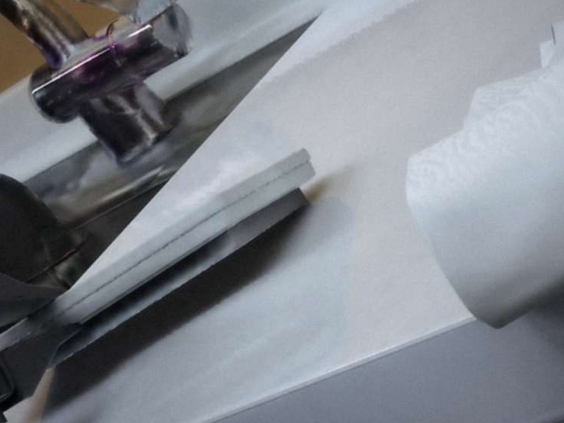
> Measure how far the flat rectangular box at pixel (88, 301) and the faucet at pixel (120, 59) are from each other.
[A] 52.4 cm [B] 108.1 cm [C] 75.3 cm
A
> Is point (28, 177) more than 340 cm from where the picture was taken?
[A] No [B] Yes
A
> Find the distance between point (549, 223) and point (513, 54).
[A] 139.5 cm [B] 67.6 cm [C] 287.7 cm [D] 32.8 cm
D
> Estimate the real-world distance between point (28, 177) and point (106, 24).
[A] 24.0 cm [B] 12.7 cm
B
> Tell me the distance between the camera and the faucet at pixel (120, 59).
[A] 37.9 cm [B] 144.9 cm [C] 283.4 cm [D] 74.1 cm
B
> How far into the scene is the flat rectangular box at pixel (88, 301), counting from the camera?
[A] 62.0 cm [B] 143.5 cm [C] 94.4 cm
C
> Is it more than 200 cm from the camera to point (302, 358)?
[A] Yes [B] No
B
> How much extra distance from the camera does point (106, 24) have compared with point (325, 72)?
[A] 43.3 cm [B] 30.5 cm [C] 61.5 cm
A
